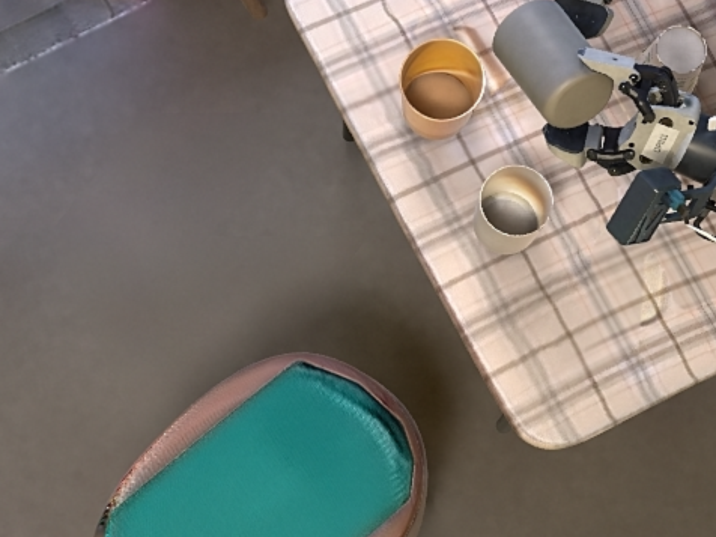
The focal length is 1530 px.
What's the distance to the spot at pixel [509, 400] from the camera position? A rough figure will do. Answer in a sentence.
The depth is 1.6 metres.
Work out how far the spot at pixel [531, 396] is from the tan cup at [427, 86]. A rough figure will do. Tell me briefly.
~0.3 metres
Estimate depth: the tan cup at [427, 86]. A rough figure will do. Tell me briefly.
Maybe 1.6 metres.
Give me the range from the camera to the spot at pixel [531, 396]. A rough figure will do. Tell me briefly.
Approximately 1.6 metres.
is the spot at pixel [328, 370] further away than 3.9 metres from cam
no
